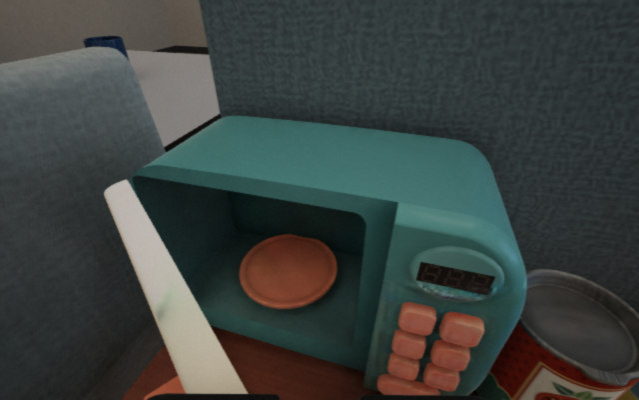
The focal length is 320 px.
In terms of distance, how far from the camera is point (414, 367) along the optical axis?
17.6 centimetres

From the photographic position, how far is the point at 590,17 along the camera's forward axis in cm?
16.1

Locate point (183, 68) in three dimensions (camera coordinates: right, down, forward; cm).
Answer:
(-38.9, -37.4, 89.9)

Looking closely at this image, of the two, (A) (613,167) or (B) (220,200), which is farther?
(B) (220,200)

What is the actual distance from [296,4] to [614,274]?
0.296 m

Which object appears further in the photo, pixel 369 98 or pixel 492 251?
pixel 369 98

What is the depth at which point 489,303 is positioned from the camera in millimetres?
142

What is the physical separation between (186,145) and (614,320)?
0.265 meters

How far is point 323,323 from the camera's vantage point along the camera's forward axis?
22.9cm

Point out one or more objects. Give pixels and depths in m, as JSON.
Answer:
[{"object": "orange plate", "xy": [304, 272], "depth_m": 0.259}]

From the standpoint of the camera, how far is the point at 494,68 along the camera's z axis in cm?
18.5

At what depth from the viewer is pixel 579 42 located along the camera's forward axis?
16.8 centimetres

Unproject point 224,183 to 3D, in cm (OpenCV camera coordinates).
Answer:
(-5.0, -0.9, 16.4)

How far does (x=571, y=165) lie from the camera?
20.2 centimetres

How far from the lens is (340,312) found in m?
0.237

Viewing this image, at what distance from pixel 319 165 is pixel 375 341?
106mm

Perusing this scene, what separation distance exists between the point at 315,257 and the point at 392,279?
129 mm

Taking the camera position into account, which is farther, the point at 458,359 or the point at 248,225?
the point at 248,225
